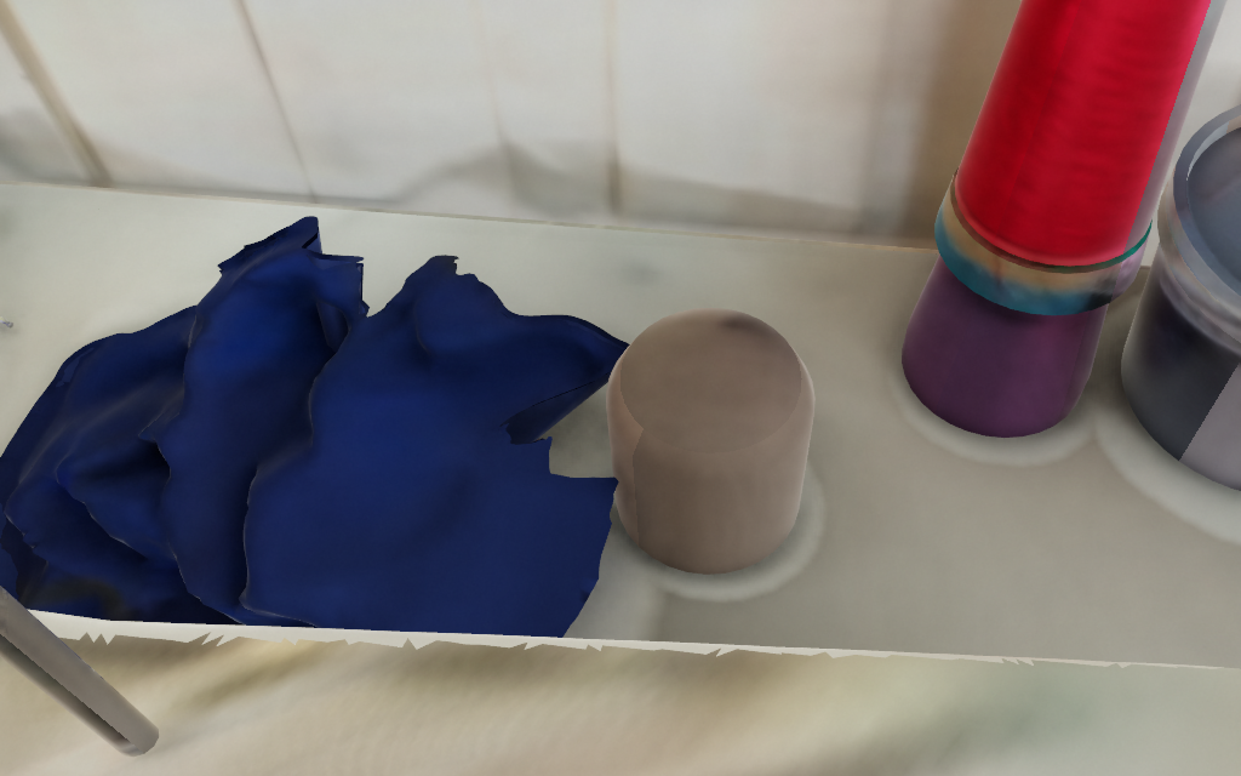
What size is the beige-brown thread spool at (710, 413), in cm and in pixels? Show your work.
Actual span ≈ 9.0 cm
Edges: (710, 307), (710, 574)
Apparent span = 574 − 307 = 267 px
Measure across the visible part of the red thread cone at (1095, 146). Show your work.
Actual span ≈ 5.6 cm
Edges: (980, 109), (1168, 170)
Apparent span = √((1168 − 980)² + (170 − 109)²) = 198 px
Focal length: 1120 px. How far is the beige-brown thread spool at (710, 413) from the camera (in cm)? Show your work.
Distance = focal length × actual span / apparent span = 1120 × 9.0 / 267 = 37.8 cm
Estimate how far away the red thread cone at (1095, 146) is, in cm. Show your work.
Distance = focal length × actual span / apparent span = 1120 × 5.6 / 198 = 31.7 cm
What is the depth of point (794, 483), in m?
0.36
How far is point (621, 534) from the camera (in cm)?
39.6
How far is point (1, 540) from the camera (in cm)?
40.5
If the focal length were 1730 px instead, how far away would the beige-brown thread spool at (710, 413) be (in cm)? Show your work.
Distance = focal length × actual span / apparent span = 1730 × 9.0 / 267 = 58.3 cm
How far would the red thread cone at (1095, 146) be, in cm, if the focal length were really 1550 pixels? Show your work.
Distance = focal length × actual span / apparent span = 1550 × 5.6 / 198 = 43.8 cm
